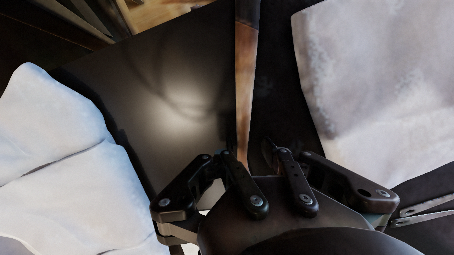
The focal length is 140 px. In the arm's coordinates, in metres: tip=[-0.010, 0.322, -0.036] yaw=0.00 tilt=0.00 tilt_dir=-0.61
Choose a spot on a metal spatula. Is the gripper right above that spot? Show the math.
Metal spatula: pixel (424, 205)
Where the gripper would land: (245, 139)
Error right in the picture ≈ 0.304 m
Error up in the picture ≈ -0.128 m
Picture right, in the arm's axes = (cos(yaw), sin(yaw)) = (cos(0.00), sin(0.00)) = (1.000, 0.000)
Picture up, in the arm's axes = (-sin(yaw), cos(yaw)) = (0.000, 1.000)
Move = error right × picture right + error up × picture up = 0.304 × (1.000, 0.000) + (-0.128) × (0.000, 1.000) = (0.304, -0.128) m
Target = tip + move = (-0.010, 0.322) + (0.304, -0.128) = (0.294, 0.194) m
Length of the move = √(0.304² + (-0.128)²) = 0.330 m
Lined up (within 0.02 m)? 0.330 ≥ 0.02, so no
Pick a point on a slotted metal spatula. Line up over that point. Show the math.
Slotted metal spatula: pixel (435, 214)
Where the gripper would land: (245, 139)
Error right in the picture ≈ 0.335 m
Error up in the picture ≈ -0.151 m
Picture right, in the arm's axes = (cos(yaw), sin(yaw)) = (cos(0.00), sin(0.00)) = (1.000, 0.000)
Picture up, in the arm's axes = (-sin(yaw), cos(yaw)) = (0.000, 1.000)
Move = error right × picture right + error up × picture up = 0.335 × (1.000, 0.000) + (-0.151) × (0.000, 1.000) = (0.335, -0.151) m
Target = tip + move = (-0.010, 0.322) + (0.335, -0.151) = (0.325, 0.171) m
Length of the move = √(0.335² + (-0.151)²) = 0.367 m
Lined up before the move (within 0.02 m)? 0.367 ≥ 0.02, so no
